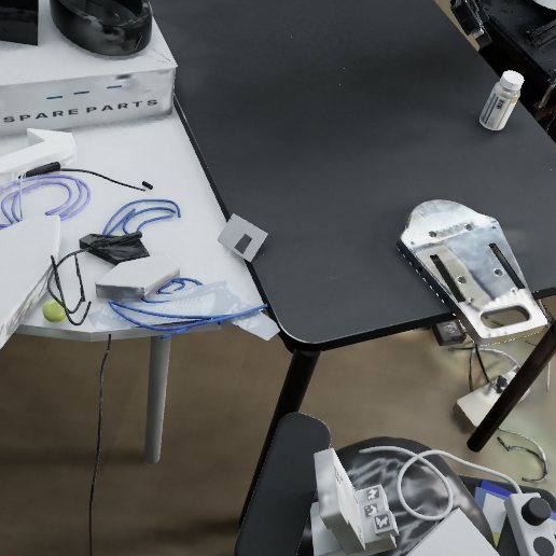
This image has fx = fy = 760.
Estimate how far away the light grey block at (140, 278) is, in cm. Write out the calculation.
True size ~ 13.2 cm
Edge pixels: (95, 288), (179, 270)
Apparent size = sqrt((179 - 95)**2 + (288 - 270)**2) = 86 px
Depth = focal length * true size / apparent size = 760 * 13.2 / 86 = 116.7 cm
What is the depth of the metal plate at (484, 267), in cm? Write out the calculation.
True size ~ 28.5 cm
Edge pixels: (422, 203), (528, 335)
Apparent size = sqrt((528 - 422)**2 + (335 - 203)**2) = 169 px
Depth = focal length * true size / apparent size = 760 * 28.5 / 169 = 128.2 cm
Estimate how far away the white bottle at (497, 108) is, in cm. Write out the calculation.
True size ~ 8.5 cm
Edge pixels: (488, 128), (507, 89)
Apparent size = sqrt((507 - 488)**2 + (128 - 89)**2) = 43 px
Depth = focal length * true size / apparent size = 760 * 8.5 / 43 = 150.2 cm
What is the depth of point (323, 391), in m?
1.927
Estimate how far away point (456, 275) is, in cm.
120.0
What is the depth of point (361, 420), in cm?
188.9
